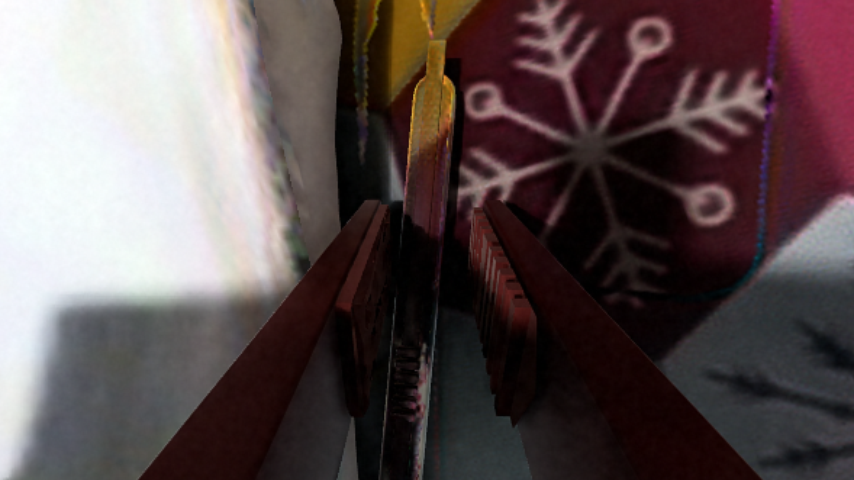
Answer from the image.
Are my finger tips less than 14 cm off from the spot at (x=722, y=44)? yes
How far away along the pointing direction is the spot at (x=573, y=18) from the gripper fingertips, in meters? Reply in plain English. The gripper's remaining advance to be level with the spot at (x=573, y=18) is 0.031 m.
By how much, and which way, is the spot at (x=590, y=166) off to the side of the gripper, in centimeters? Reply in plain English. The arm's lateral step to align the jaws with the spot at (x=590, y=166) is 4.0 cm right.
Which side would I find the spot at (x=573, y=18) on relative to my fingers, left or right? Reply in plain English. To grasp the spot at (x=573, y=18), the jaws have to slide right.
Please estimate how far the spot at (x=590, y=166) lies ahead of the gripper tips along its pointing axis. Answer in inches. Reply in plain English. Counting only the direction the gripper points, the spot at (x=590, y=166) is ahead of the jaw tips by 0.5 in.
